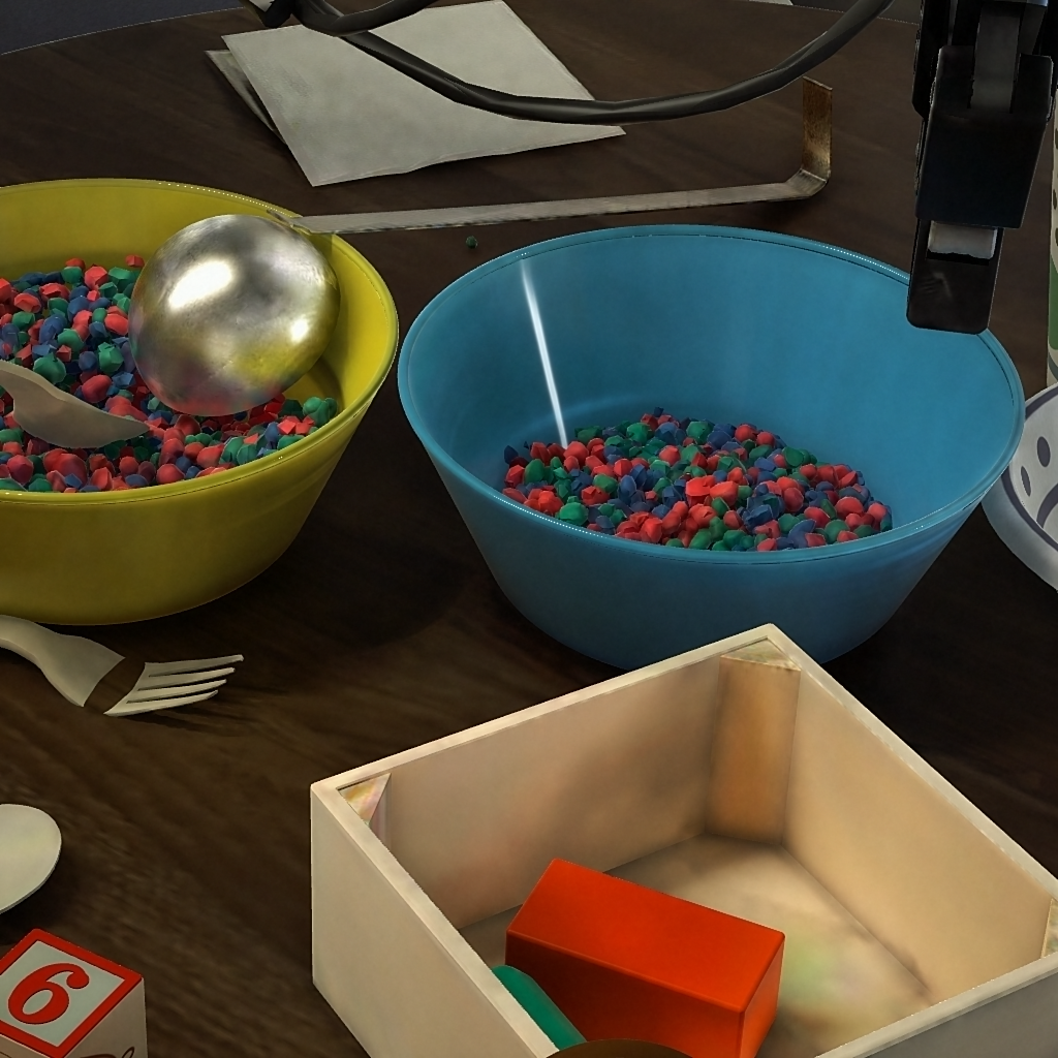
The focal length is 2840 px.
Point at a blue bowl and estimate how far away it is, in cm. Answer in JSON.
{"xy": [626, 601], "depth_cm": 75.0}
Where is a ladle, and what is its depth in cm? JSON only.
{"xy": [198, 356], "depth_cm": 82.1}
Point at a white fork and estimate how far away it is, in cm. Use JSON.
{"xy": [87, 658], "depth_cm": 78.4}
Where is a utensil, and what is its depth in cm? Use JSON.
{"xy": [76, 427], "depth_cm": 82.0}
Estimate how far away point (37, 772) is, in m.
0.748
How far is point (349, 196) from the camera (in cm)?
101.6
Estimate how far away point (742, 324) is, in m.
0.870
